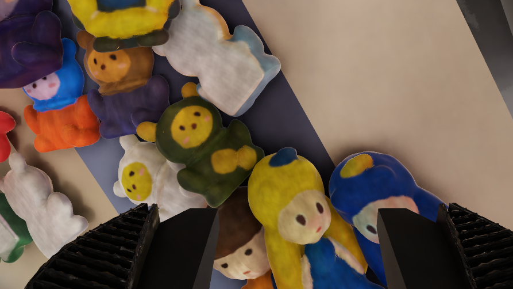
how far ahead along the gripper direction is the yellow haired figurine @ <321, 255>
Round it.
4 cm

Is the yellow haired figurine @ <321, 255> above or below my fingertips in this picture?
below

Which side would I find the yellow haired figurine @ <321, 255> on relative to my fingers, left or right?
right

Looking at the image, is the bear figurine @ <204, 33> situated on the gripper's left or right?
left

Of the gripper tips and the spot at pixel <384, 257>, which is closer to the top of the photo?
the gripper tips

